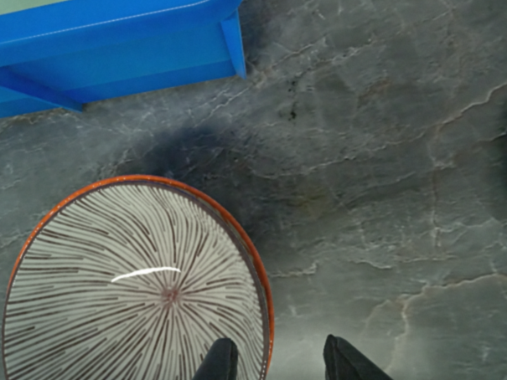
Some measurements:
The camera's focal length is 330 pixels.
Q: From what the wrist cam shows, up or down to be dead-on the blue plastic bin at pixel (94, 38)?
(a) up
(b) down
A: (a) up
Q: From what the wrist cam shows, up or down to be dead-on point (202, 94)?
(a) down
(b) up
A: (b) up
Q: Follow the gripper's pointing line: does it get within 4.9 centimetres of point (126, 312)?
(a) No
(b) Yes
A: (a) No
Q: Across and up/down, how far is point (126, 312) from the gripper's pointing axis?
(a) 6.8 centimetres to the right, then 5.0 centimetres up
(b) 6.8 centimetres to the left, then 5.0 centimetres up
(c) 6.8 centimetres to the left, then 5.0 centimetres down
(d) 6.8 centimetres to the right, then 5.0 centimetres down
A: (c) 6.8 centimetres to the left, then 5.0 centimetres down
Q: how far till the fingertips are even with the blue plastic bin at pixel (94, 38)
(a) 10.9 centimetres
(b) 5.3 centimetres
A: (b) 5.3 centimetres
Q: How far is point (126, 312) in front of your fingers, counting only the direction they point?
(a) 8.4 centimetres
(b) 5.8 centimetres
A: (a) 8.4 centimetres
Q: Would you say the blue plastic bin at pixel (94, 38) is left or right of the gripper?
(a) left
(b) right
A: (a) left
